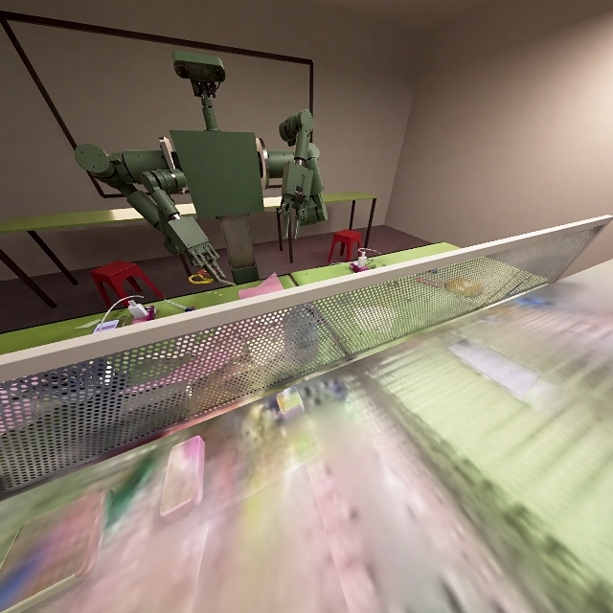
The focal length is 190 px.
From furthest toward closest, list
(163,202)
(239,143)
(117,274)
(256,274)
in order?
(117,274), (256,274), (239,143), (163,202)

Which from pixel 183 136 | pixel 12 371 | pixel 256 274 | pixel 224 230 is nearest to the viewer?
pixel 12 371

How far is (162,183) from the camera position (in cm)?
61.8

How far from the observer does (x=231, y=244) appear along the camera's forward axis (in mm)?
983

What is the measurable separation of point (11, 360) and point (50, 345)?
0.035m

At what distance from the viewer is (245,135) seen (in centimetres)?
75.7

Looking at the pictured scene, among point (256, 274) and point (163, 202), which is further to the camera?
point (256, 274)

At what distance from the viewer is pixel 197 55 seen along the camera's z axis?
635mm

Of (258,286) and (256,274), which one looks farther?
(256,274)

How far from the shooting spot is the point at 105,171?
0.671 m

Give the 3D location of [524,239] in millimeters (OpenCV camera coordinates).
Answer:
(682, -208, 609)

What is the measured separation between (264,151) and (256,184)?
0.126 m

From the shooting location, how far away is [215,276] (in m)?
0.699

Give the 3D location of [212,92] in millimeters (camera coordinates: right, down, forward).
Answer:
(-342, -777, 706)

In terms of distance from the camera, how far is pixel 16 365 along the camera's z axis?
0.253 meters

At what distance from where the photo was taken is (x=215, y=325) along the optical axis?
338mm

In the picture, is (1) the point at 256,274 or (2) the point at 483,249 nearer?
(2) the point at 483,249

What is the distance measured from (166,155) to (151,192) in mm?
198

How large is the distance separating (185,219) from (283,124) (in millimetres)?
462

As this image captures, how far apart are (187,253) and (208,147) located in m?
0.428

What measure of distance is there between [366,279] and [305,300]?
0.146 metres

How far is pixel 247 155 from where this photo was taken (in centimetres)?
79.4

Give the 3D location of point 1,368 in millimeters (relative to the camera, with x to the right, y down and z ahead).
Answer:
(-389, 79, 248)
